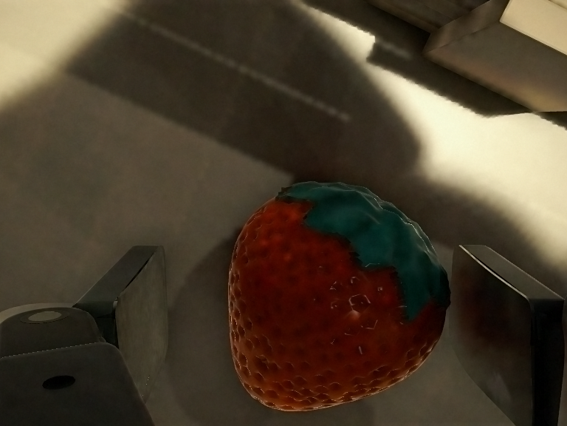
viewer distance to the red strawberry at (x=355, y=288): 97 mm
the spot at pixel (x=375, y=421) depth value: 147 mm
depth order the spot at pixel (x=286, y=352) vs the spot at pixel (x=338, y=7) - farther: The spot at pixel (x=338, y=7)
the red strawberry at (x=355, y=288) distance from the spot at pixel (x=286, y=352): 17 mm
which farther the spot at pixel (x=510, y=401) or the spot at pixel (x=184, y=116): The spot at pixel (x=184, y=116)
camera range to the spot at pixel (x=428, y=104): 133 mm
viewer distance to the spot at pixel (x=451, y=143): 135 mm
